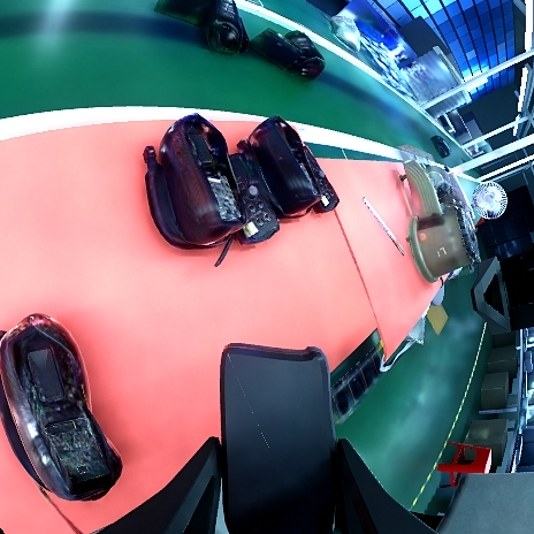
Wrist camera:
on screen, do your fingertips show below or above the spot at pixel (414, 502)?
Above.

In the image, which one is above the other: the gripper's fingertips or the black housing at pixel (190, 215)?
The black housing at pixel (190, 215).

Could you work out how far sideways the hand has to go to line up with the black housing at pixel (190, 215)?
6.5 cm to the left.

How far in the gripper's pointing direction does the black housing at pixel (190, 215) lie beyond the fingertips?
Approximately 12.1 cm.

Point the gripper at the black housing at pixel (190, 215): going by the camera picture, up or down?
Up.

